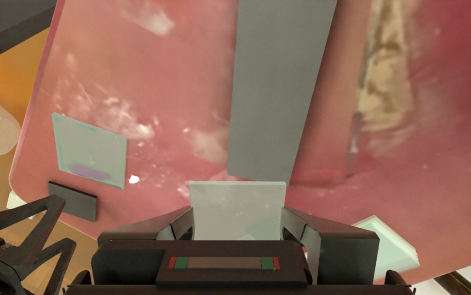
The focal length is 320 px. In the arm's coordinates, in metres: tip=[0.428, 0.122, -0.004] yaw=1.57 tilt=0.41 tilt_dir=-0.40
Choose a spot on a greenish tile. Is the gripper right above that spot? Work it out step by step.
Greenish tile: pixel (77, 148)
Going straight down, the gripper lands at: (251, 147)
Error right in the image ≈ -0.168 m
Error up in the image ≈ -0.041 m
Image right, in the arm's axes = (cos(yaw), sin(yaw)) = (cos(1.57), sin(1.57)) = (0.001, 1.000)
Image up, in the arm's axes = (-sin(yaw), cos(yaw)) = (-1.000, 0.001)
Move = error right × image right + error up × image up = -0.168 × (0.001, 1.000) + (-0.041) × (-1.000, 0.001) = (0.041, -0.168) m
New position = tip + move = (0.428, 0.122) + (0.041, -0.168) = (0.469, -0.046) m
Distance to move = √(0.041² + (-0.168)²) = 0.173 m
Lined up (within 0.02 m)? 0.173 ≥ 0.02, so no
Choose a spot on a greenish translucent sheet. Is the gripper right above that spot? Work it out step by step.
Greenish translucent sheet: pixel (364, 221)
Going straight down, the gripper lands at: (251, 147)
Error right in the image ≈ 0.107 m
Error up in the image ≈ -0.092 m
Image right, in the arm's axes = (cos(yaw), sin(yaw)) = (cos(1.57), sin(1.57)) = (0.001, 1.000)
Image up, in the arm's axes = (-sin(yaw), cos(yaw)) = (-1.000, 0.001)
Move = error right × image right + error up × image up = 0.107 × (0.001, 1.000) + (-0.092) × (-1.000, 0.001) = (0.092, 0.107) m
New position = tip + move = (0.428, 0.122) + (0.092, 0.107) = (0.520, 0.229) m
Distance to move = √(0.092² + 0.107²) = 0.141 m
Lined up (within 0.02 m)? 0.141 ≥ 0.02, so no
